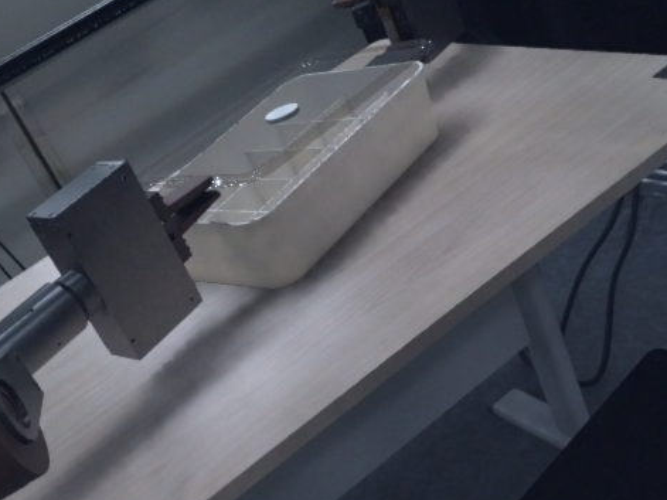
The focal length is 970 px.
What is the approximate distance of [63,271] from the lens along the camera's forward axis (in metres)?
0.778

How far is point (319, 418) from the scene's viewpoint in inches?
28.01

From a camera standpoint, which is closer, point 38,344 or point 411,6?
point 38,344

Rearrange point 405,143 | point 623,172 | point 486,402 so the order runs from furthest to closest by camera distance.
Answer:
point 486,402, point 405,143, point 623,172

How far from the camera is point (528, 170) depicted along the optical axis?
0.897 metres

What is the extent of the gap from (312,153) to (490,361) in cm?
47.8

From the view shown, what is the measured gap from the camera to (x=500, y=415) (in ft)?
5.142

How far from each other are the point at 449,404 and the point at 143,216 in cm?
65.7

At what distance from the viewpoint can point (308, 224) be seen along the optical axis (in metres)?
0.888

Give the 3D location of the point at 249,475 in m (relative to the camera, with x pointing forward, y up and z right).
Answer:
(0.688, -0.163, -0.060)

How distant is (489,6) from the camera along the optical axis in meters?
2.395

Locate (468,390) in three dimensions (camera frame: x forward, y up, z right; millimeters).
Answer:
(1330, -193, 184)

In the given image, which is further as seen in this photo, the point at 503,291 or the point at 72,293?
the point at 503,291

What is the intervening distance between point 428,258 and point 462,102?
307 mm

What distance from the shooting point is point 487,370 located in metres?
1.342

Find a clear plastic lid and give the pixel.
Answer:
(289, 123)

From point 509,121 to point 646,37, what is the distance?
126.8 cm

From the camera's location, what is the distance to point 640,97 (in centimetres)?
93.4
